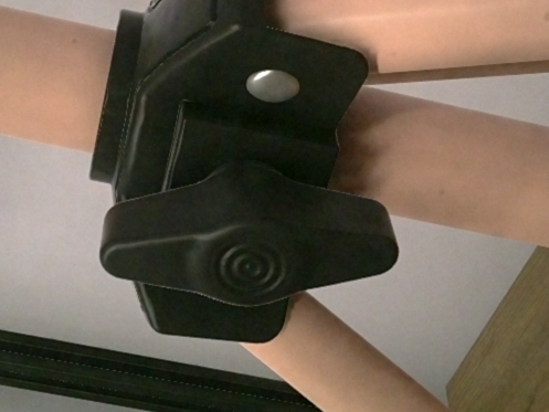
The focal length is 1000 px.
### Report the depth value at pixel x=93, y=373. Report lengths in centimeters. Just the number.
74.3

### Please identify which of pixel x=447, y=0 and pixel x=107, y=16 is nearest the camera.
pixel x=447, y=0

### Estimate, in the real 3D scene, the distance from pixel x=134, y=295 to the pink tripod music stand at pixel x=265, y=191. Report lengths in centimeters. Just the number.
61.1

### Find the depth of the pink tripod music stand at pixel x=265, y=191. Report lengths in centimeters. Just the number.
12.4

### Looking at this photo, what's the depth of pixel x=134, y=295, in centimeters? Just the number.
72.4

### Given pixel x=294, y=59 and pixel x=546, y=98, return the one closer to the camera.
pixel x=294, y=59

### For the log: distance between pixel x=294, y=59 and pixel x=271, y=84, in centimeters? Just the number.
0.5

